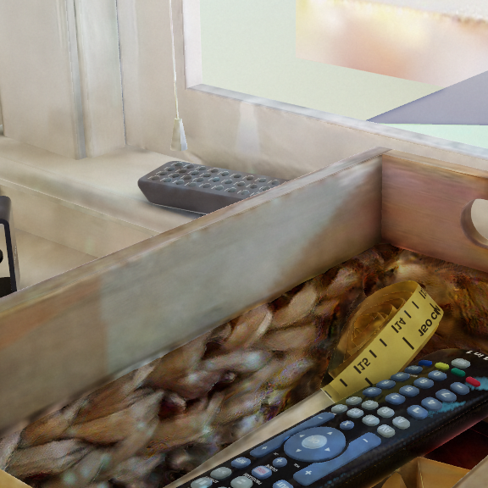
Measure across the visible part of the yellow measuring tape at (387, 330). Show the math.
Real size ~ 6.7 cm
Opposite edges: (325, 393), (426, 292)
Size in pixels = sqrt((426 - 325)**2 + (393 - 292)**2) = 143 px
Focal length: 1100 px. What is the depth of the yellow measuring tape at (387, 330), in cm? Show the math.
Depth = focal length * real size / size in pixels = 1100 * 6.7 / 143 = 51.5 cm
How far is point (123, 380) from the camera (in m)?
0.43
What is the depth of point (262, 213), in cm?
47.6
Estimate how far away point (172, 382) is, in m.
0.45
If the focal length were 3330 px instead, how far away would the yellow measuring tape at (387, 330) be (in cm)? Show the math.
Depth = focal length * real size / size in pixels = 3330 * 6.7 / 143 = 156.0 cm
